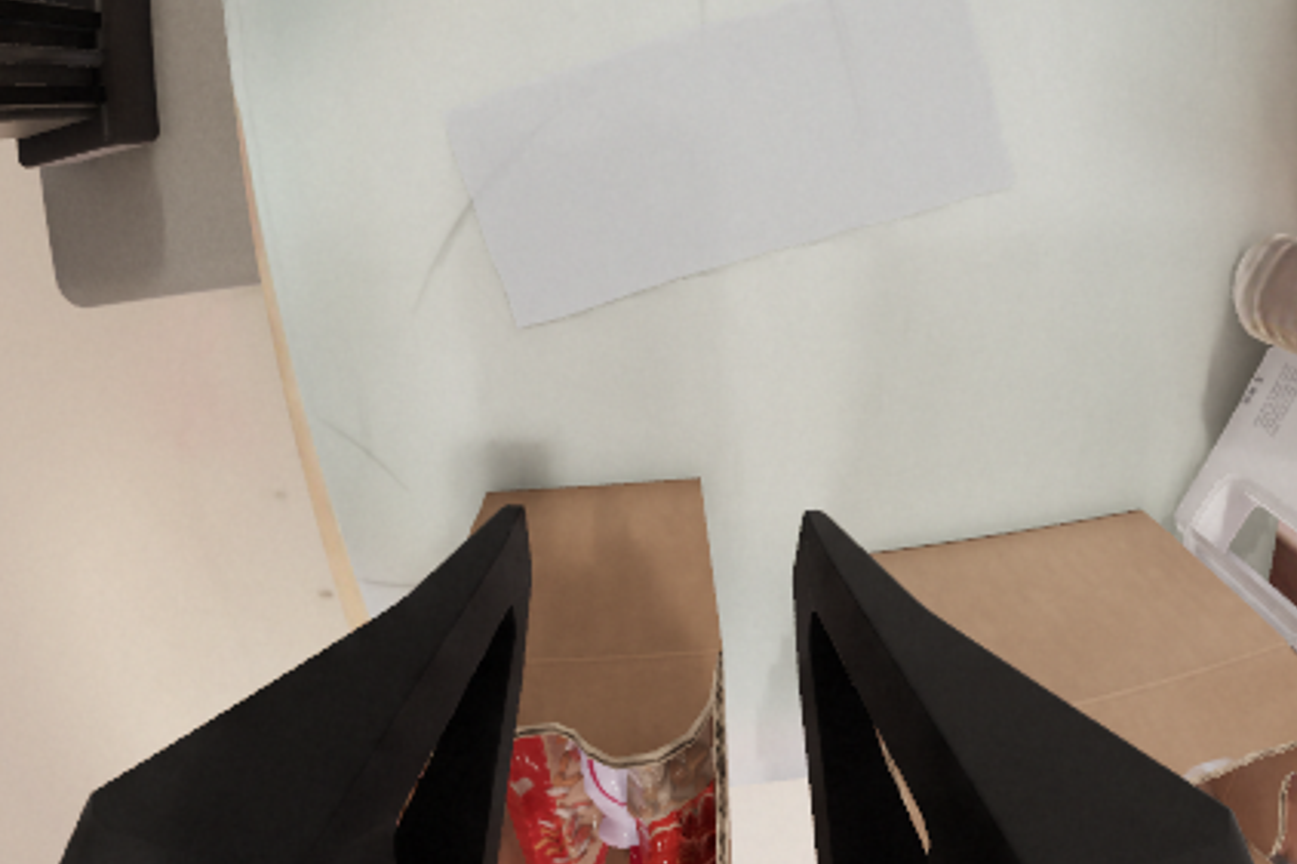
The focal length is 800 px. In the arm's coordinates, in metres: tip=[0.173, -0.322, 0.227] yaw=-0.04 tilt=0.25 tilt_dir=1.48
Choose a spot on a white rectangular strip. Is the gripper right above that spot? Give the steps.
White rectangular strip: pixel (840, 87)
Going straight down, the gripper lands at: (656, 264)
Gap right in the image ≈ 0.081 m
Gap up in the image ≈ 0.083 m
Image right, in the arm's axes = (cos(yaw), sin(yaw)) = (cos(-0.04), sin(-0.04)) = (0.999, -0.040)
Image up, in the arm's axes = (-sin(yaw), cos(yaw)) = (0.040, 0.999)
Move = gap right · image right + gap up · image up = 0.081 · (0.999, -0.040) + 0.083 · (0.040, 0.999) = (0.084, 0.080) m
Goal = tip + move = (0.173, -0.322) + (0.084, 0.080) = (0.257, -0.242) m
Length of the move = √(0.084² + 0.080²) = 0.116 m
Lined up (within 0.02 m)? 0.116 ≥ 0.02, so no
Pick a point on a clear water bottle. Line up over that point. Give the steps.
Clear water bottle: pixel (1280, 296)
Going straight down, the gripper lands at: (656, 264)
Gap right in the image ≈ 0.317 m
Gap up in the image ≈ 0.007 m (measured in the arm's xy plane; from this camera angle, the point appears below the landing spot)
Image right, in the arm's axes = (cos(yaw), sin(yaw)) = (cos(-0.04), sin(-0.04)) = (0.999, -0.040)
Image up, in the arm's axes = (-sin(yaw), cos(yaw)) = (0.040, 0.999)
Move = gap right · image right + gap up · image up = 0.317 · (0.999, -0.040) + 0.007 · (0.040, 0.999) = (0.317, -0.006) m
Goal = tip + move = (0.173, -0.322) + (0.317, -0.006) = (0.490, -0.328) m
Length of the move = √(0.317² + (-0.006)²) = 0.317 m
Lined up already (within 0.02 m)? 0.317 ≥ 0.02, so no
